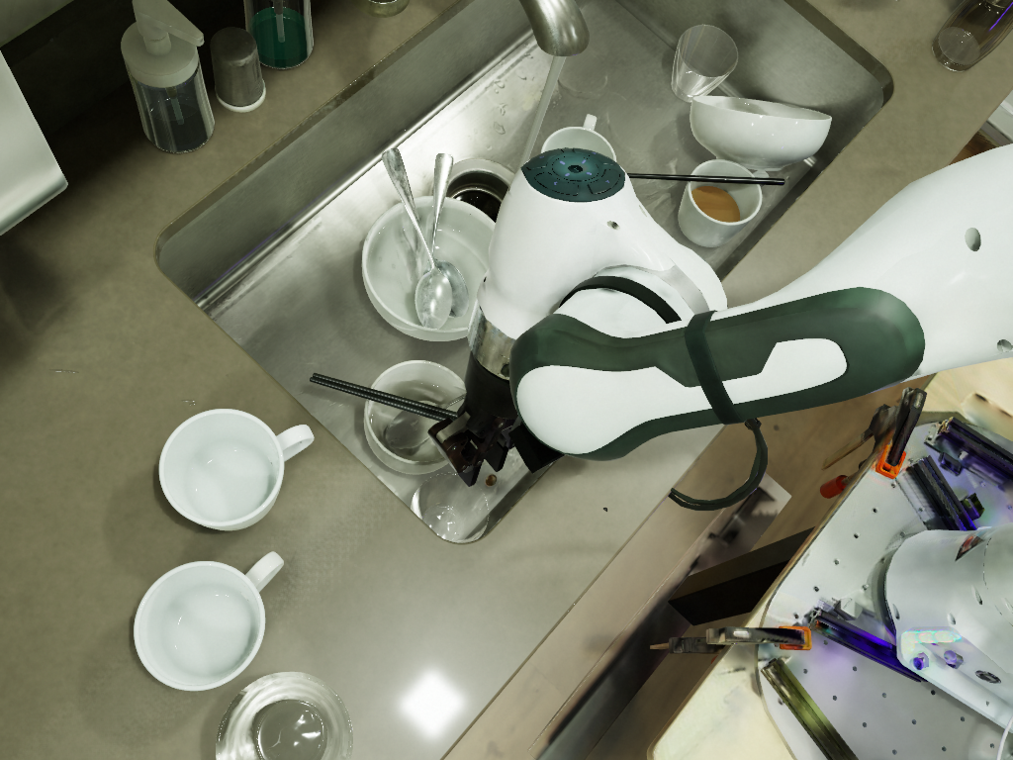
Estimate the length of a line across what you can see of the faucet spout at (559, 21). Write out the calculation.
True span: about 4.3 cm
Edges: (533, 33), (581, 13)
Span in pixels = sqrt((581 - 533)^2 + (33 - 13)^2) = 52 px
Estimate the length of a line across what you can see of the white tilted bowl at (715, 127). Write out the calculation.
True span: about 15.2 cm
Edges: (690, 124), (821, 145)
Span in pixels = sqrt((821 - 690)^2 + (145 - 124)^2) = 133 px
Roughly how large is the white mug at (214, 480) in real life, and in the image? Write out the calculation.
True span: about 8.9 cm
Edges: (191, 519), (255, 416)
Span in pixels = sqrt((255 - 191)^2 + (519 - 416)^2) = 121 px
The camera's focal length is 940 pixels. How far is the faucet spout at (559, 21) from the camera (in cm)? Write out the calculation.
Distance = focal length * true span / span in pixels = 940 * 4.3 / 52 = 77.7 cm
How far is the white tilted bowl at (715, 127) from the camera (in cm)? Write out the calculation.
Distance = focal length * true span / span in pixels = 940 * 15.2 / 133 = 107.4 cm
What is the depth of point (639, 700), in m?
1.681
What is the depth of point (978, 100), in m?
1.053
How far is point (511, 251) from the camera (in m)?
0.654
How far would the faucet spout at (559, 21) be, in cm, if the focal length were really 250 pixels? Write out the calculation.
Distance = focal length * true span / span in pixels = 250 * 4.3 / 52 = 20.7 cm
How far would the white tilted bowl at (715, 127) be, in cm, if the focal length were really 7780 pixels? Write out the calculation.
Distance = focal length * true span / span in pixels = 7780 * 15.2 / 133 = 889.1 cm
